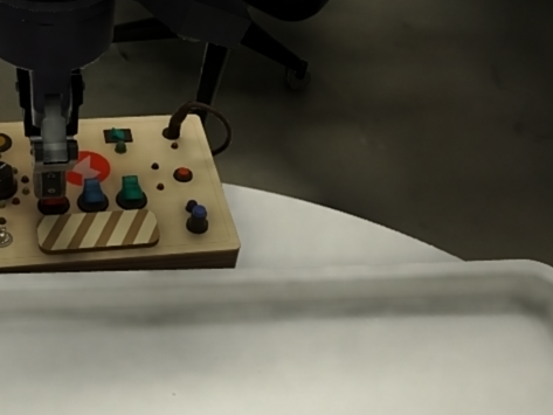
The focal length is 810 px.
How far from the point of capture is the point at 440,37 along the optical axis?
7.589 feet

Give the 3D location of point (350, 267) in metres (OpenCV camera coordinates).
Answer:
(0.049, 0.040, 0.560)

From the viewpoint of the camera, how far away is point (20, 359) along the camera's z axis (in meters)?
0.490

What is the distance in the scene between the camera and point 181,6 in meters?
0.409

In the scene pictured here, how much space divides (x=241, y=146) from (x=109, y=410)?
1.381 m

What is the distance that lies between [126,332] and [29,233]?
95mm

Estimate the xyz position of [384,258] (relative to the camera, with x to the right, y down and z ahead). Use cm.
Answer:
(7.8, 3.8, 61.6)

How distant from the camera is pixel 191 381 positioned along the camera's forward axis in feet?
1.646

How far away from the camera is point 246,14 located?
0.422 m

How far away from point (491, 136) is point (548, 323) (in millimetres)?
1486

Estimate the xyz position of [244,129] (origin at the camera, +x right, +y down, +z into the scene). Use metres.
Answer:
(-0.075, -0.181, 1.879)

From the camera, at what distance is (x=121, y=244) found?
0.532 metres

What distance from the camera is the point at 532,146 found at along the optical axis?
201.8 cm

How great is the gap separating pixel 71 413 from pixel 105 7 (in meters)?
0.236

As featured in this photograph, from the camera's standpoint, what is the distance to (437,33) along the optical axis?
2329 mm

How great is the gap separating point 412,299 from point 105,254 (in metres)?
0.214

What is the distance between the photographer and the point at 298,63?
1.933 meters
